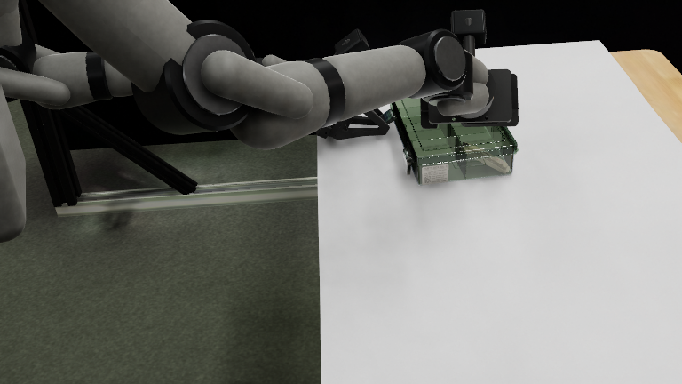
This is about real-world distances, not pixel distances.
straight-line distance the spot at pixel <356, 196> to the spot at pixel <581, 105> ... 0.40 m
distance camera to the spot at pixel <581, 105> ... 1.20 m
nearer of the spot at pixel <132, 126> and the spot at pixel <552, 279> ... the spot at pixel <552, 279>
the spot at pixel <98, 155> camera range ... 2.58 m
depth of the spot at pixel <356, 196> ... 1.03 m
estimated depth of the spot at pixel <503, 194> ... 1.01 m
camera depth of the spot at pixel <265, 51> ... 2.36 m
